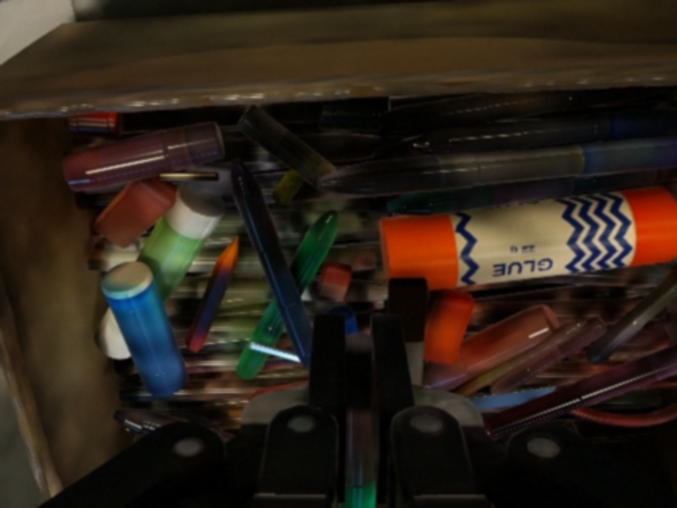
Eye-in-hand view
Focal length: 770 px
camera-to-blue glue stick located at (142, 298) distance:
24 centimetres
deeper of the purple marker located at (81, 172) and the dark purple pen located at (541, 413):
The dark purple pen
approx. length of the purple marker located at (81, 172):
5 centimetres
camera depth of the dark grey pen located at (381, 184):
21 centimetres
